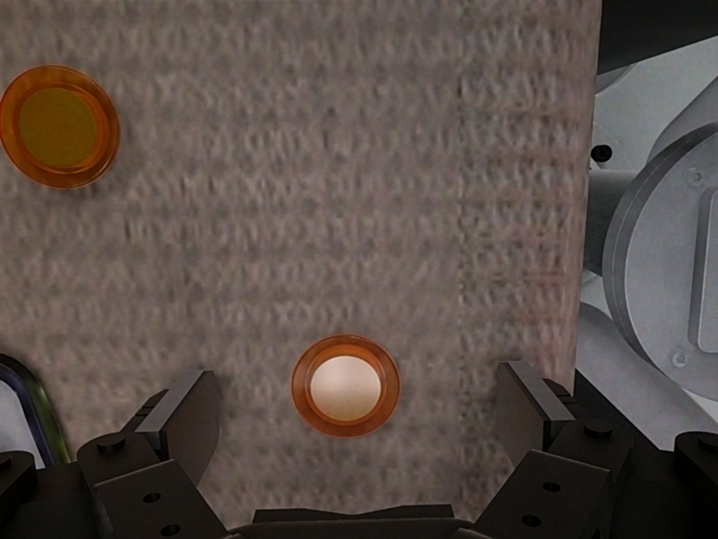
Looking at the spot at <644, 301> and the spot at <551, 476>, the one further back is the spot at <644, 301>.
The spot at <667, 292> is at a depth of 37.9 centimetres.
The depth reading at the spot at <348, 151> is 14.4 centimetres.
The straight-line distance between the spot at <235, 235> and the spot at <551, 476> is 9.9 centimetres.
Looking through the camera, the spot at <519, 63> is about 14.0 centimetres away.
